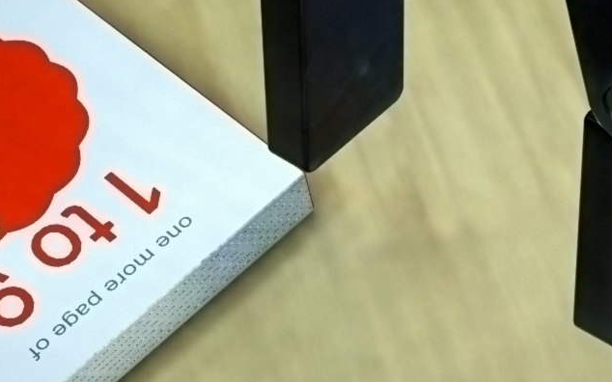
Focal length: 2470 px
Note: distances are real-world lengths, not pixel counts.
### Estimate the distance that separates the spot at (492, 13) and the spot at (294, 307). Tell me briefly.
Roughly 8.3 centimetres in a straight line.

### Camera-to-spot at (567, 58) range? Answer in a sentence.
The camera is 52.1 centimetres from the spot at (567, 58).

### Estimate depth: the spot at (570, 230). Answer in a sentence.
Its depth is about 49.5 centimetres.

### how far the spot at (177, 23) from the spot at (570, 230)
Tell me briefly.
Somewhere around 10.5 centimetres.

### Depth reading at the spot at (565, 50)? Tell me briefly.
52.3 centimetres or so.

